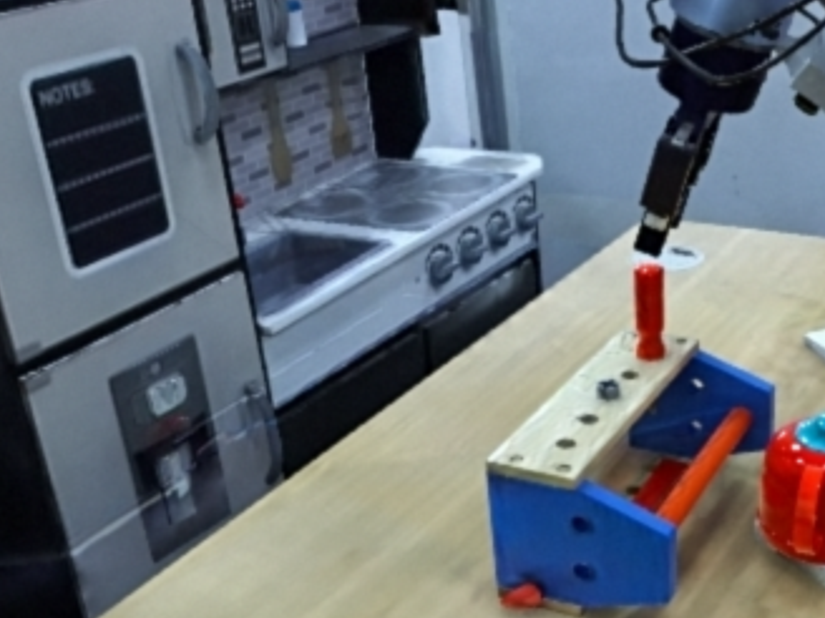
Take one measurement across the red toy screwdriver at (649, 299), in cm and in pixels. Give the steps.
Actual size ≈ 8.2 cm
Edges: (648, 264), (651, 361)
Size in the image = √((651 - 648)² + (361 - 264)²) = 97 px
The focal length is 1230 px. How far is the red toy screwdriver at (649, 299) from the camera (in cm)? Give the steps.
Depth = focal length · actual size / size in the image = 1230 · 8.2 / 97 = 104.0 cm
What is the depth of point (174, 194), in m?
1.169
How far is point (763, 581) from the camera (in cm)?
93.8
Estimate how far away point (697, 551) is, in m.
0.978
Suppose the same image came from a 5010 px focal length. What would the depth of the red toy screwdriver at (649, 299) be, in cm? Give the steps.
Depth = focal length · actual size / size in the image = 5010 · 8.2 / 97 = 423.5 cm
